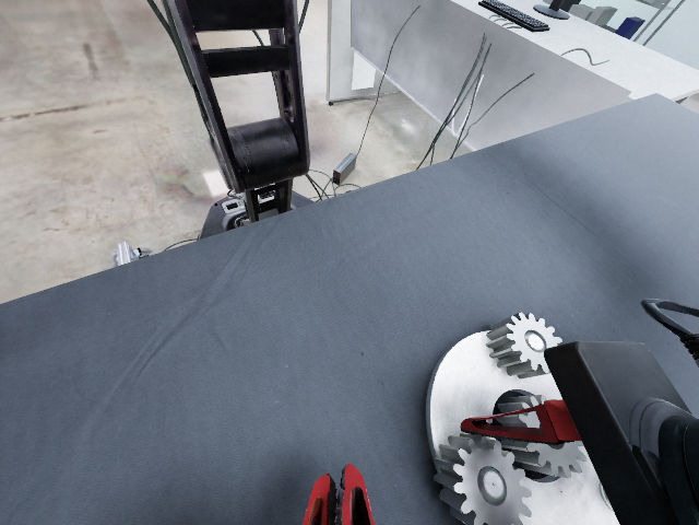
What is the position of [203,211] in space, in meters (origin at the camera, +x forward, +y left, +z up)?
(1.345, 0.778, 0.271)

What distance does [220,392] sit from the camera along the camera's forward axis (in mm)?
166

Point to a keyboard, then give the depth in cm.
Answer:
(501, 9), 123.8 cm

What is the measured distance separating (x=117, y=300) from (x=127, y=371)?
5.6 cm

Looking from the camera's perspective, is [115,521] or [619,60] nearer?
[115,521]

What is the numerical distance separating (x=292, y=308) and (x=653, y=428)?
18.7 centimetres

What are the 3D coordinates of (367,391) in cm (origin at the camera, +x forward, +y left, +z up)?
(17.7, -1.3, -9.0)

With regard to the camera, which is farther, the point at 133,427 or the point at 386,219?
the point at 386,219

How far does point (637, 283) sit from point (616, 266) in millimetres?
23

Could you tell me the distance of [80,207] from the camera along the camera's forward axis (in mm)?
1266

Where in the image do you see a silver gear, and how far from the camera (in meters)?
(469, 505), 0.125 meters

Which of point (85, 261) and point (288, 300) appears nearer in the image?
point (288, 300)

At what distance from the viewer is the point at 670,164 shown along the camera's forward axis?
1.304 feet

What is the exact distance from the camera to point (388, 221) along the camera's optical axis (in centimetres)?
26.2

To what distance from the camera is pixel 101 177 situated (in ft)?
4.53

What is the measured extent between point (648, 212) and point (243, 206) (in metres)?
1.04

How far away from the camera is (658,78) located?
3.410 ft

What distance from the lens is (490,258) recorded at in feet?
0.83

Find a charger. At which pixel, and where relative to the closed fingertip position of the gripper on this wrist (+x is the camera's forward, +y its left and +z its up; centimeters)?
[342, 168], offset (142.2, 3.9, 64.4)

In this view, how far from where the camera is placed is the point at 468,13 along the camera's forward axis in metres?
1.01
